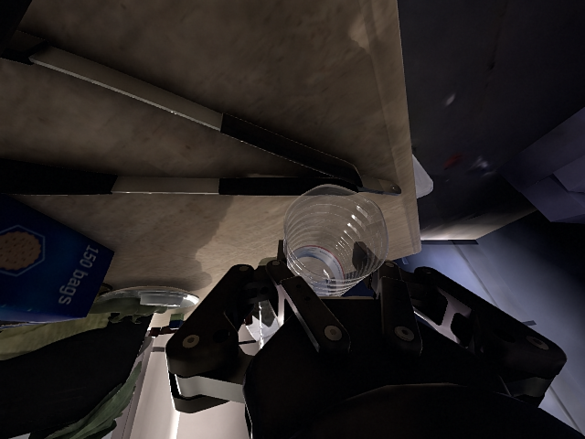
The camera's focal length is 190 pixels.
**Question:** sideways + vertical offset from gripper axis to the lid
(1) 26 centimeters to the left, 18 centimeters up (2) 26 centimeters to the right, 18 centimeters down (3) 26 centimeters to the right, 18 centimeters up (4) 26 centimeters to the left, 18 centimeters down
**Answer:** 4

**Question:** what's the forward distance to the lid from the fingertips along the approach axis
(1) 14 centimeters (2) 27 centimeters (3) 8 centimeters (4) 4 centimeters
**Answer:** 1

